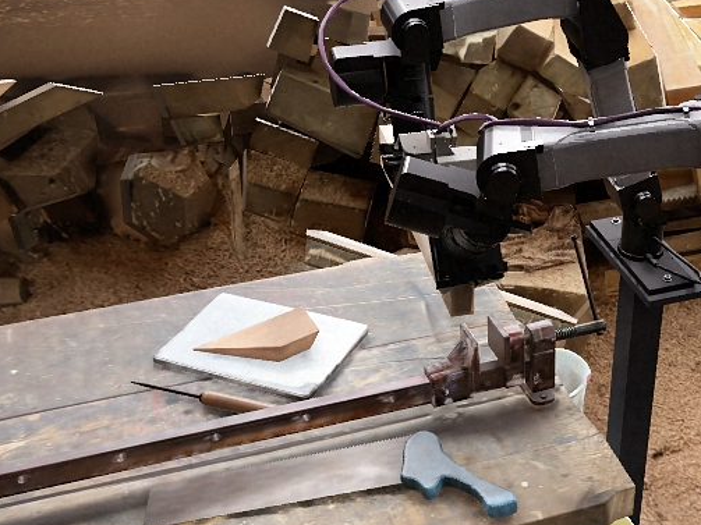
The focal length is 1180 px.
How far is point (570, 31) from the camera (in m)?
1.55
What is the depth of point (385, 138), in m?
1.67
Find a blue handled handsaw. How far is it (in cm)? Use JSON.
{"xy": [219, 492], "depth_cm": 136.3}
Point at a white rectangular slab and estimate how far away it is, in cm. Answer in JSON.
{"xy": [289, 372], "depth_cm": 154.3}
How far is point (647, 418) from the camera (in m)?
1.94
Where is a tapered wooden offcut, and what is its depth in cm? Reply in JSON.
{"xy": [262, 341], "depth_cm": 156.4}
